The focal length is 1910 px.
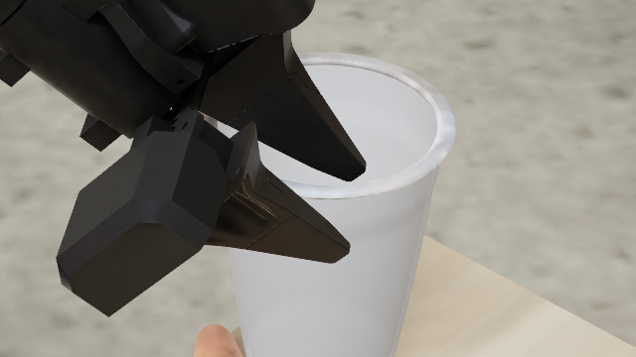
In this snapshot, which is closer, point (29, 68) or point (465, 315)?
point (29, 68)

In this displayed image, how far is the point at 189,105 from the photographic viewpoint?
2.212 ft

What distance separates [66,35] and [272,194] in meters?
0.094

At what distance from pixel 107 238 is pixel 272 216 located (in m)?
0.082

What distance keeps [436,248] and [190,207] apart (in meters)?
0.296

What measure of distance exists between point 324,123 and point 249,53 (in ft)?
0.132

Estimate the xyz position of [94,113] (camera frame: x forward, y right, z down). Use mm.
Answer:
(686, -80, -23)

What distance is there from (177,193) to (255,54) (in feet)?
0.379

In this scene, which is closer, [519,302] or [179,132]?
[179,132]

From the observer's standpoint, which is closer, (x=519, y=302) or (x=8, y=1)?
(x=8, y=1)

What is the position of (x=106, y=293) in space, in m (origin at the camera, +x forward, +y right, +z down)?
(0.647, -0.072, 0.039)

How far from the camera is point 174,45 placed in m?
0.654

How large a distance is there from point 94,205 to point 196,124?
0.045 metres

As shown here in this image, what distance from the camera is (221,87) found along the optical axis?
0.738m

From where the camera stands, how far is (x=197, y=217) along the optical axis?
0.624 m

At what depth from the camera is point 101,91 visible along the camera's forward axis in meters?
0.673

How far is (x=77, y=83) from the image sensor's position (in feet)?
2.206

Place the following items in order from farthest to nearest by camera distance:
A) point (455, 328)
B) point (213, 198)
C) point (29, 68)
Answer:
1. point (455, 328)
2. point (29, 68)
3. point (213, 198)

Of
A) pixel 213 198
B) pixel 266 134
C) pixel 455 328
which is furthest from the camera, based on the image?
pixel 455 328

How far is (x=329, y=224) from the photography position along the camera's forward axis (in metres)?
0.709

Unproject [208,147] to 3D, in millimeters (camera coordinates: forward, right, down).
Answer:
(646, -37, -11)

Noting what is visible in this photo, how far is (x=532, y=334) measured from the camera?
0.852 meters

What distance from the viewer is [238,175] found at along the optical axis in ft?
2.145
